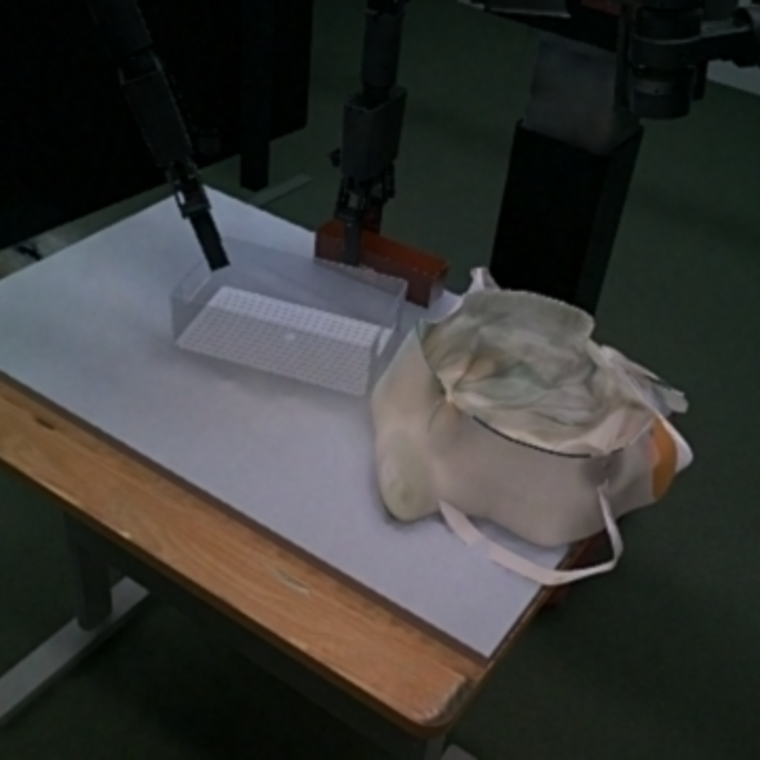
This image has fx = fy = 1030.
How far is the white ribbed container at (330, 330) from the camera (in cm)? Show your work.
True span ≈ 27.0 cm
Edge pixels: (175, 286), (394, 341)
Span in the image = sqrt((394 - 175)^2 + (341 - 286)^2) = 226 px
Depth = focal length * true span / span in the image = 1030 * 27.0 / 226 = 123.1 cm
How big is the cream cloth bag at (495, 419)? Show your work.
True span ≈ 29.5 cm
Edge pixels: (399, 350), (624, 514)
Span in the image = sqrt((624 - 399)^2 + (514 - 350)^2) = 278 px
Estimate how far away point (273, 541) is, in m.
1.041
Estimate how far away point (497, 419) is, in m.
1.190
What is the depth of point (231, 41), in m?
2.874
